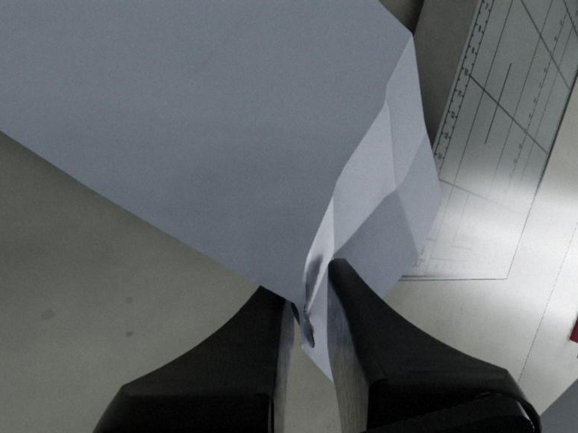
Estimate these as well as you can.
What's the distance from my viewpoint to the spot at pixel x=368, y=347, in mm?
65mm
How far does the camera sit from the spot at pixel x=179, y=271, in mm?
150mm
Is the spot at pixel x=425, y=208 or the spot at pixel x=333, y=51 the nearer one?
The spot at pixel x=333, y=51
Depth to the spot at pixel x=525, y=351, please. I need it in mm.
592mm
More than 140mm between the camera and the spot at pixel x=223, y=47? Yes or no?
No
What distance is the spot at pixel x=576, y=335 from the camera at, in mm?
879mm
